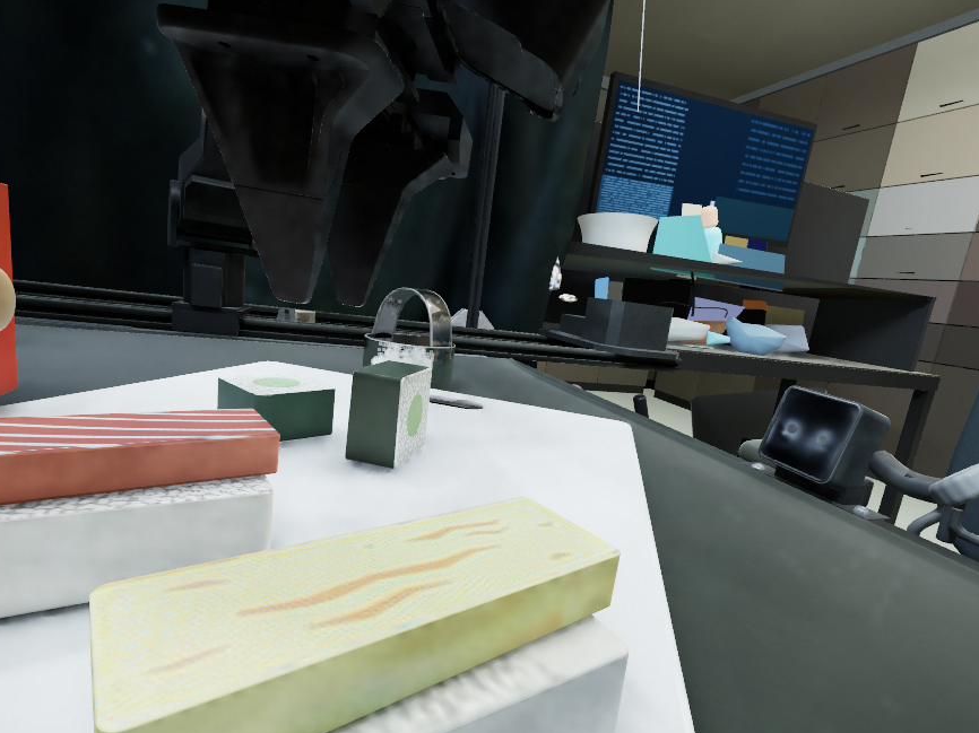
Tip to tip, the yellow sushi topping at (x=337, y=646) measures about 7 cm.
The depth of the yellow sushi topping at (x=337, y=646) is 6 cm.
